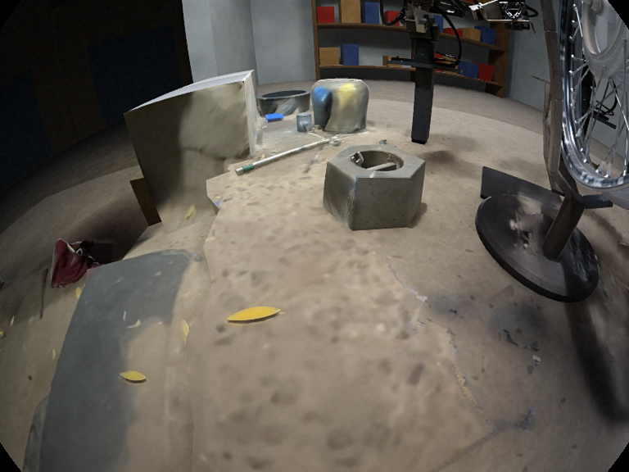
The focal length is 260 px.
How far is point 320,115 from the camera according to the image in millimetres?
846

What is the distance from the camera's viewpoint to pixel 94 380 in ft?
1.064

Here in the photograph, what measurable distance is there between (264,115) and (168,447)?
4.242 feet

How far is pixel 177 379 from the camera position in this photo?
0.344 metres

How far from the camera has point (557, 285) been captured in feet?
0.861

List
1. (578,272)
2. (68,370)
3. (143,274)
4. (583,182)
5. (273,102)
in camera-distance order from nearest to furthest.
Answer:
(583,182) < (578,272) < (68,370) < (143,274) < (273,102)

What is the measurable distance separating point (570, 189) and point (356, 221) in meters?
0.350

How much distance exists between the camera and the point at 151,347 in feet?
1.287

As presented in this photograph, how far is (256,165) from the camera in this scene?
2.111 ft

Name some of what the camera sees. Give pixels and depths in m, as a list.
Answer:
- dark basin (284, 100): 1.073 m
- dark red cloth (65, 256): 0.632 m
- wheel stand (562, 262): 0.290 m
- large hex nut (357, 208): 0.406 m

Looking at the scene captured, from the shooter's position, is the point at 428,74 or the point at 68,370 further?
the point at 428,74

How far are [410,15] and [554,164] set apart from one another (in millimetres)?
443

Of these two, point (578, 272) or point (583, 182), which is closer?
point (583, 182)

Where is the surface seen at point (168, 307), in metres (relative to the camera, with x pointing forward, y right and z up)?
(0.474, -0.309, -0.152)

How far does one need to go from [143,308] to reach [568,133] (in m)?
0.901

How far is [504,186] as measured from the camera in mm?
516

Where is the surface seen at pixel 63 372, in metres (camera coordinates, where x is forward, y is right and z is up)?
(0.329, -0.570, -0.310)

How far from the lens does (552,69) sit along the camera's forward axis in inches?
6.89
